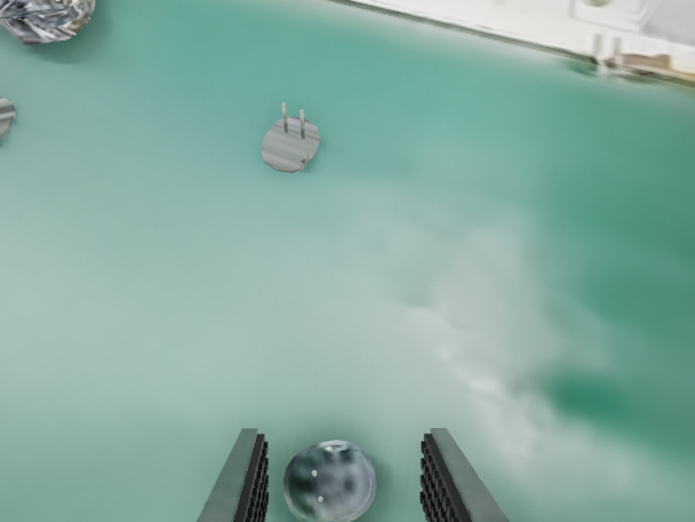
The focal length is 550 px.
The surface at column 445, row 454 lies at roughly 0.137 m from the camera.
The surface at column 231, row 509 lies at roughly 0.111 m from the camera.
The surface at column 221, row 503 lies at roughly 0.113 m from the camera.
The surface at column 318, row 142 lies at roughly 0.220 m from the camera.
